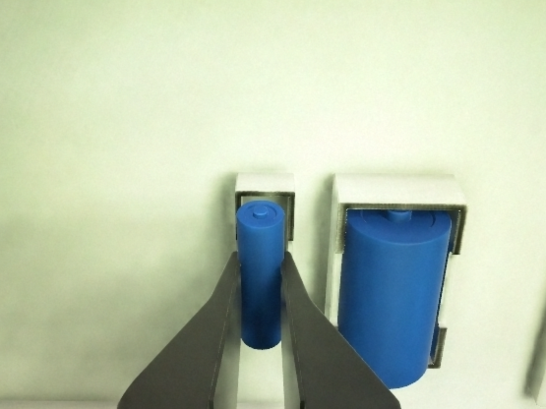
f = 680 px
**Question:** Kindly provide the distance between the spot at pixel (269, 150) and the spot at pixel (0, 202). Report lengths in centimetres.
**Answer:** around 9.2 cm

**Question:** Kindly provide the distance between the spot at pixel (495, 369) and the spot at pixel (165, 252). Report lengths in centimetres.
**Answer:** around 13.6 cm

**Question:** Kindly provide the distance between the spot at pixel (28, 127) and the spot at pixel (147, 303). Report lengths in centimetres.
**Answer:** around 7.6 cm

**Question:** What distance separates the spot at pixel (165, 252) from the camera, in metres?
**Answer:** around 0.237 m

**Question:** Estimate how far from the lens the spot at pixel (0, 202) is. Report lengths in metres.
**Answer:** around 0.227 m

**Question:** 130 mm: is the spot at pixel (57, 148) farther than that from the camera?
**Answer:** yes

